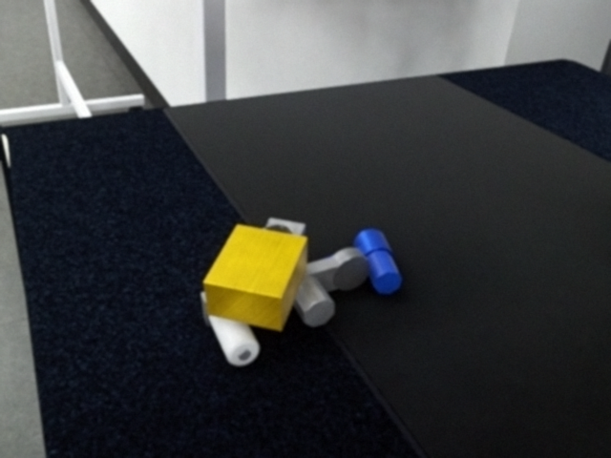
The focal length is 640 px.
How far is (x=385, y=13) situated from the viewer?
923 millimetres

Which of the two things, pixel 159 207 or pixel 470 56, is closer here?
pixel 159 207

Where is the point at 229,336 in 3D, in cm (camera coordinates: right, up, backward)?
(-3.4, -4.8, -28.6)

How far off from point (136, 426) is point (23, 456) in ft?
3.166

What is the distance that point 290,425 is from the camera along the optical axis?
0.865 ft

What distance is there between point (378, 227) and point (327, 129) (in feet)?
0.487

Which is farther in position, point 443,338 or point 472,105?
point 472,105

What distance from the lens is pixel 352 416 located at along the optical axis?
269 millimetres

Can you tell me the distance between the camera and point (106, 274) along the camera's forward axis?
1.122ft

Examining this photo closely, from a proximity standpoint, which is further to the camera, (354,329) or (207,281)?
(354,329)

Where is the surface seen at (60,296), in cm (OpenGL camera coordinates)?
(-12.5, -3.4, -32.5)

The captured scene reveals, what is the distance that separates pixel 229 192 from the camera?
420 mm

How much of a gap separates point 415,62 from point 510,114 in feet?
1.114

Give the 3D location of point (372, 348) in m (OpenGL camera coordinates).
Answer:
(0.032, -0.057, -0.302)

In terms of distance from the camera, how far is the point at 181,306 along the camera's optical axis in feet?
1.060

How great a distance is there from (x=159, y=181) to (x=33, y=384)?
0.947 metres

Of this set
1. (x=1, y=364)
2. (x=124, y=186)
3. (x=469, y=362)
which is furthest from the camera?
(x=1, y=364)

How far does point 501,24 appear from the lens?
0.719m

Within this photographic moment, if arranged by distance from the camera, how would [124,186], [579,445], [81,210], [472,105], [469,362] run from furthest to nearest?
[472,105], [124,186], [81,210], [469,362], [579,445]

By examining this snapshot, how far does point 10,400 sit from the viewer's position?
117.8 centimetres

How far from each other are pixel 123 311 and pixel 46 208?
0.117 metres

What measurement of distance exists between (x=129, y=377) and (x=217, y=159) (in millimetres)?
212

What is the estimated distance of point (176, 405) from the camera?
0.882ft
